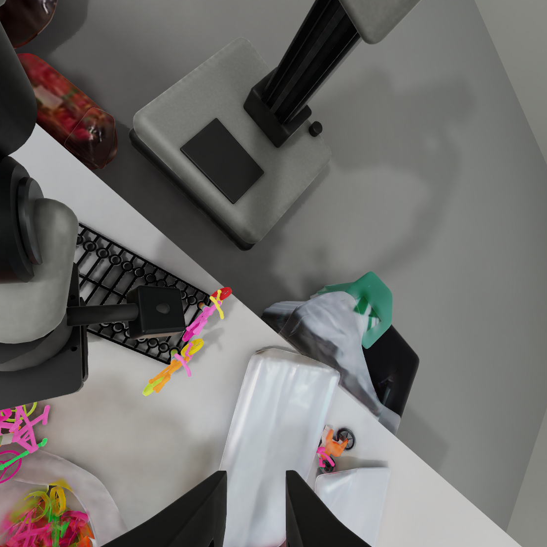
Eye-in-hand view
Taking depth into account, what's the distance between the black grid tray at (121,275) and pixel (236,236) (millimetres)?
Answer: 553
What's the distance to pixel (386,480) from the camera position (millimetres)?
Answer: 476
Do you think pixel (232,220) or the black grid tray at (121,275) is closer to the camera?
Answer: black grid tray at (121,275)
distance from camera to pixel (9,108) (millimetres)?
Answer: 101
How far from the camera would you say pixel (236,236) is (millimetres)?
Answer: 857
